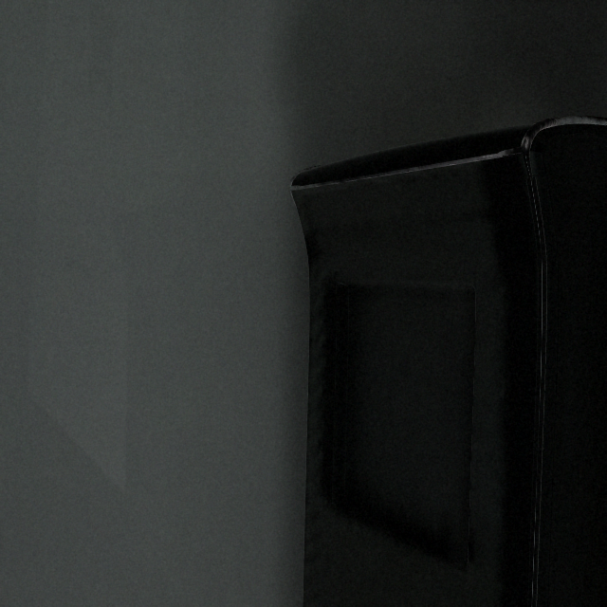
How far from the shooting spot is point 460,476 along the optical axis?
1.019ft

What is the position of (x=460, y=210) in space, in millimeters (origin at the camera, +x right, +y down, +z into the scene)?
(74, -44, 290)

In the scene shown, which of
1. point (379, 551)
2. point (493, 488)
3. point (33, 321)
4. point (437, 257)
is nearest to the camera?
point (493, 488)

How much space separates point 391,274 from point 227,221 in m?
0.161

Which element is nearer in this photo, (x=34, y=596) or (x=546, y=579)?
(x=546, y=579)

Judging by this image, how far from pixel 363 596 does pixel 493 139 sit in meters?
0.260

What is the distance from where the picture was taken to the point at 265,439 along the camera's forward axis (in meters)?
0.478

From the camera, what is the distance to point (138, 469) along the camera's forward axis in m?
0.416

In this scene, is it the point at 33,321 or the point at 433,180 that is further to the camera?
the point at 33,321

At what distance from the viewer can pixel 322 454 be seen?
0.386 meters

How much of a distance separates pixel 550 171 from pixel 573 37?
1.839 ft

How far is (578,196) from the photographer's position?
27.9 cm

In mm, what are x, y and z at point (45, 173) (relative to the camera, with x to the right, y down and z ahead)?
(-156, -79, 374)

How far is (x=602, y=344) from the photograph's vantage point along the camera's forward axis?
29.8 centimetres

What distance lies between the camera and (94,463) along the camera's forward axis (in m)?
0.398

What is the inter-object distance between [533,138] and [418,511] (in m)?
0.199

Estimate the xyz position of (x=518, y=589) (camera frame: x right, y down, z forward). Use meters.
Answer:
(0.096, 0.128, 0.275)

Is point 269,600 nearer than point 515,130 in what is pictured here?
No

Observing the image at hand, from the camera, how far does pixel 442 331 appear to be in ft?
1.049

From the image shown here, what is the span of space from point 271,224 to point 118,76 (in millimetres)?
149

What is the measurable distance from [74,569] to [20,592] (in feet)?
0.107

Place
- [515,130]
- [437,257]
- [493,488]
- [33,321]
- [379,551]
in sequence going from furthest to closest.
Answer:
[33,321] > [379,551] > [437,257] > [493,488] > [515,130]

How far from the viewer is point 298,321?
49.3 centimetres
